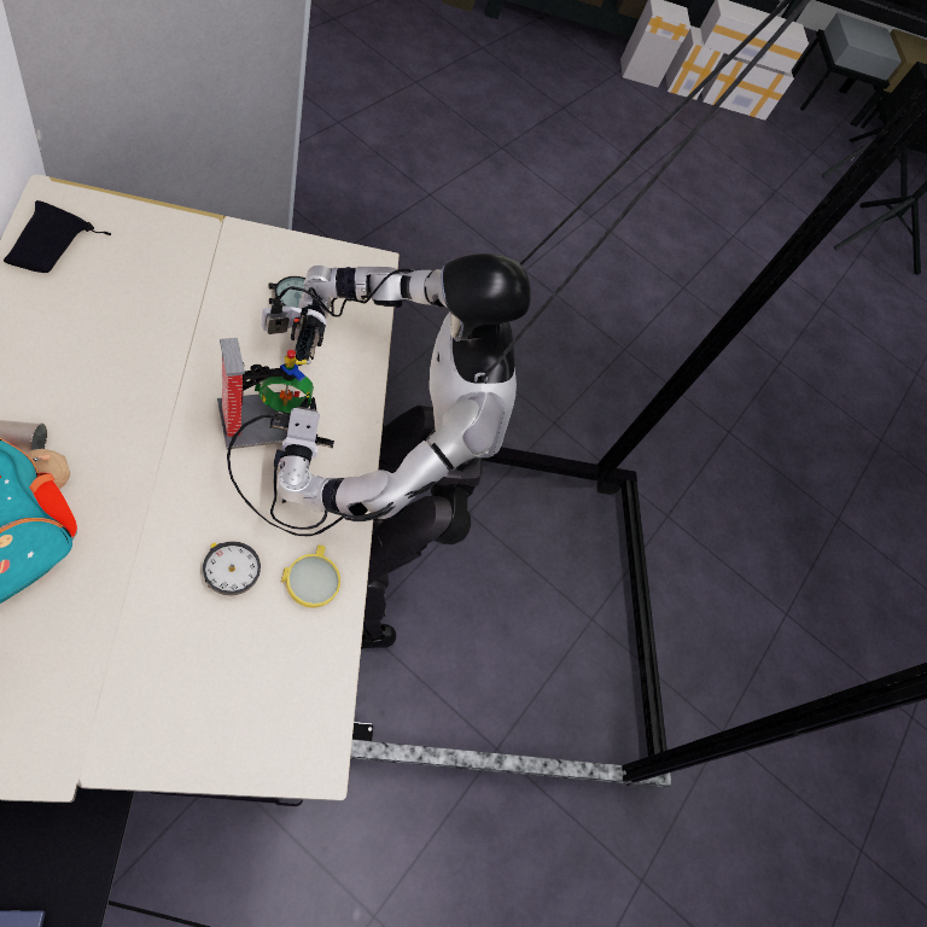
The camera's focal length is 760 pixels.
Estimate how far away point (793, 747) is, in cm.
231.3
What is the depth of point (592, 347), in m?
2.903
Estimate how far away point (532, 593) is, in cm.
233.3
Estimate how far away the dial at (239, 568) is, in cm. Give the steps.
Actual size ≈ 9.6 cm
Edges: (202, 568), (260, 568)
Apparent size = 260 - 202 = 58 px
Distance from the camera = focal length × actual size / apparent size = 760 × 9.6 / 58 = 125.8 cm
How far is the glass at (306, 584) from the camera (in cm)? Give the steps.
Actual size ≈ 9.9 cm
Edges: (289, 595), (336, 566)
Apparent size = √((336 - 289)² + (595 - 566)²) = 55 px
Distance from the camera = focal length × actual size / apparent size = 760 × 9.9 / 55 = 136.8 cm
